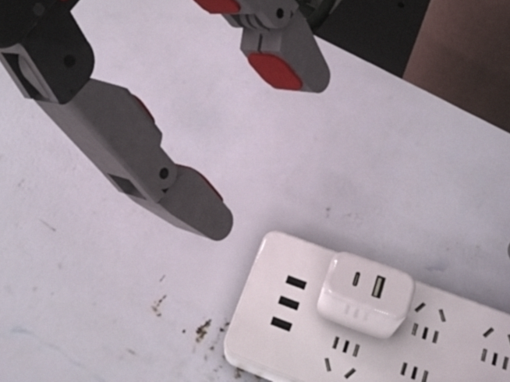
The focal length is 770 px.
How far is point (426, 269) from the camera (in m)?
0.516
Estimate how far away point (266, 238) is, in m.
0.499
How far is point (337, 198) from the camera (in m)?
0.542
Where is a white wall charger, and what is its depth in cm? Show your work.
Pixel: (364, 308)
Edge pixels: (324, 282), (409, 310)
Size in pixels = sqrt((409 - 324)**2 + (310 - 282)**2) = 89 px
Physical size ~ 4.8 cm
Distance from the camera = focal length * physical size / size in pixels = 770 * 4.8 / 89 = 41.5 cm
